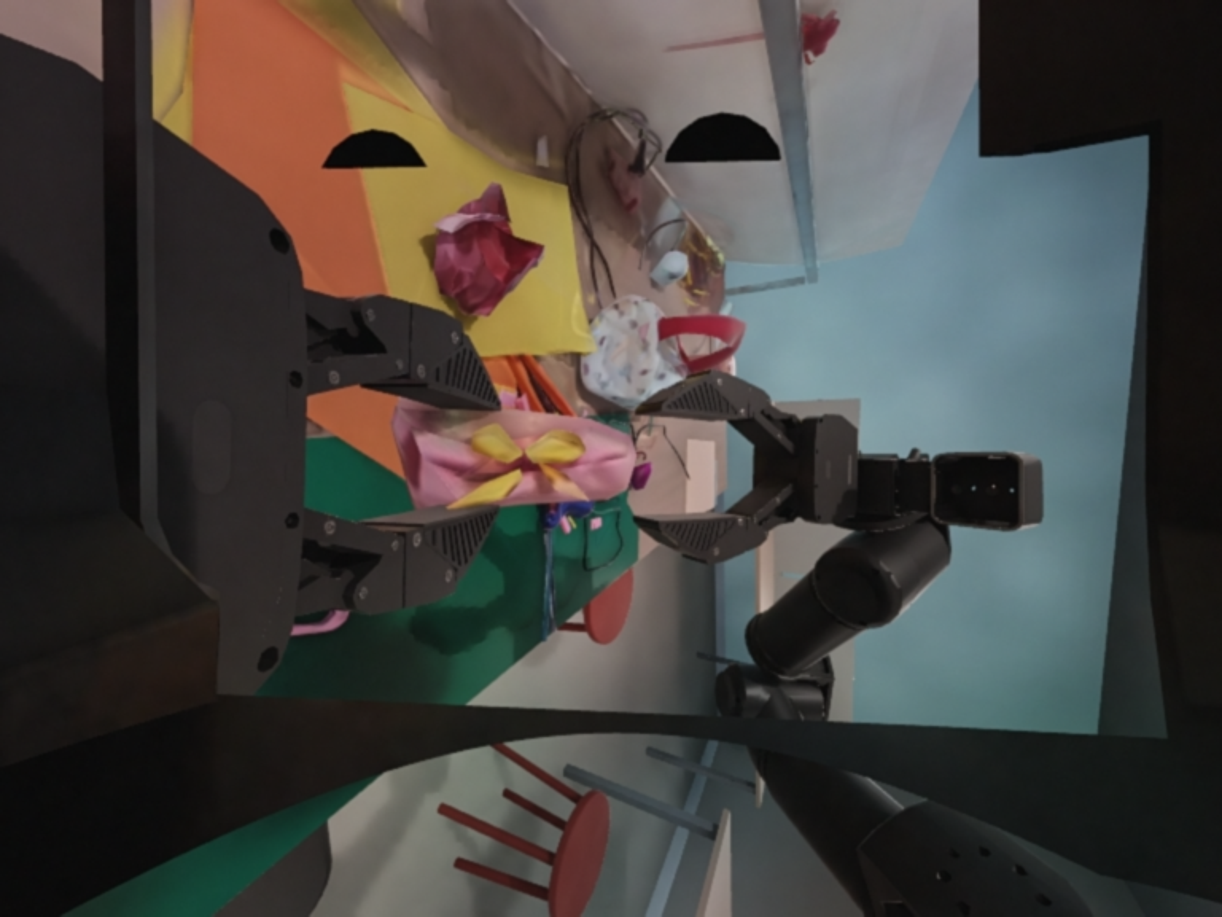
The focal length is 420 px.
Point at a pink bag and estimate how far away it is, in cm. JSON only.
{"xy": [443, 468], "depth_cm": 19.5}
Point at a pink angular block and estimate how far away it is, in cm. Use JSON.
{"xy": [616, 167], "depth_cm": 68.9}
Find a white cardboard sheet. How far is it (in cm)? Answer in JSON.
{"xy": [704, 465], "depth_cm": 124.9}
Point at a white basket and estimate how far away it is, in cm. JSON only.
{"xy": [651, 338], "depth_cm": 59.0}
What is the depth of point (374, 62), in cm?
33.8
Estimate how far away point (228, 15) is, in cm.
25.5
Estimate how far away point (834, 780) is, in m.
0.40
